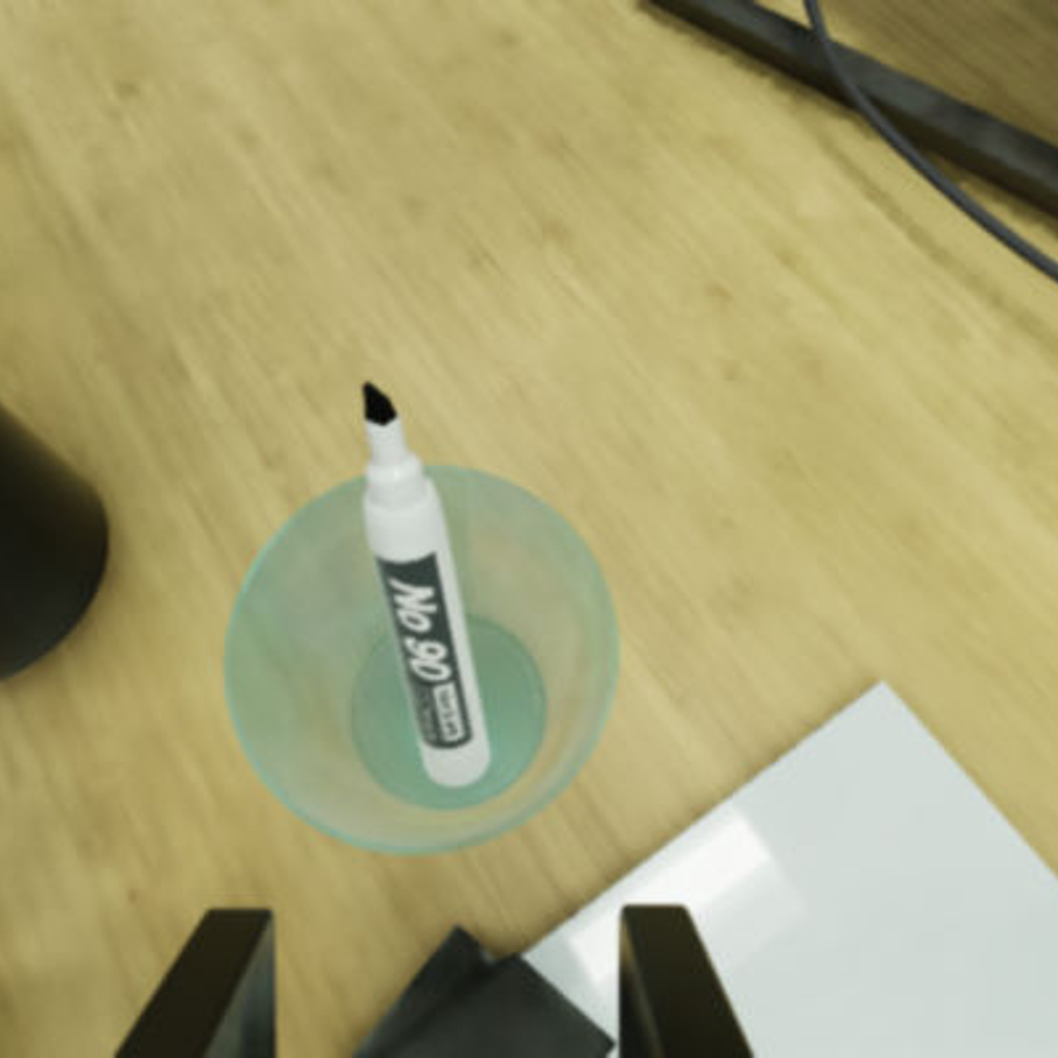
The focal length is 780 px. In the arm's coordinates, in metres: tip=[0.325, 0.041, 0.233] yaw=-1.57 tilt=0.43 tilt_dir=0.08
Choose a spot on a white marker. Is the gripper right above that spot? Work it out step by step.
White marker: at (432, 601)
Going straight down, the gripper lands at: (484, 907)
Gap right in the image: about -0.009 m
Gap up in the image: about 0.064 m
Image right, in the arm's axes = (cos(yaw), sin(yaw)) = (cos(-1.57), sin(-1.57)) = (0.001, -1.000)
Image up, in the arm's axes = (-sin(yaw), cos(yaw)) = (1.000, 0.001)
Move = gap right * image right + gap up * image up = -0.009 * (0.001, -1.000) + 0.064 * (1.000, 0.001) = (0.064, 0.009) m
Goal = tip + move = (0.325, 0.041) + (0.064, 0.009) = (0.389, 0.050) m
Length of the move = sqrt(0.064^2 + 0.009^2) = 0.065 m
Lined up (within 0.02 m)? 0.065 >= 0.02, so no
